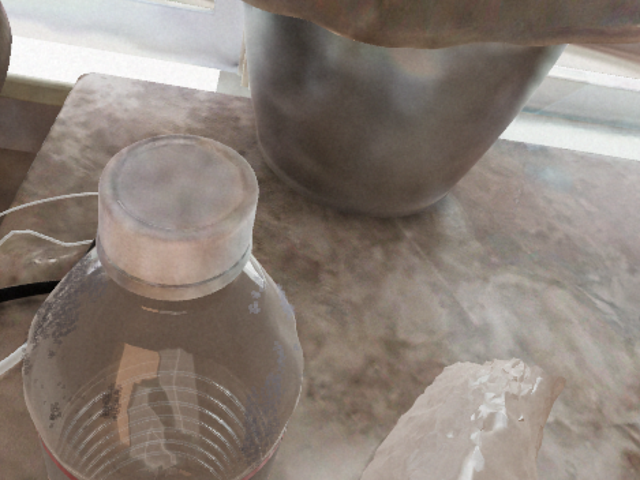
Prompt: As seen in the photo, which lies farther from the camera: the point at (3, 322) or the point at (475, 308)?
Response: The point at (475, 308)

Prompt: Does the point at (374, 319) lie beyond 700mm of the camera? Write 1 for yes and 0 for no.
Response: 0

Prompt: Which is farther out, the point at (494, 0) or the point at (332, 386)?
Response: The point at (332, 386)

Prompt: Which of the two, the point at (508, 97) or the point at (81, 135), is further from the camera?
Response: The point at (81, 135)

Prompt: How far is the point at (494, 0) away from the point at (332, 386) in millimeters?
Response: 193mm

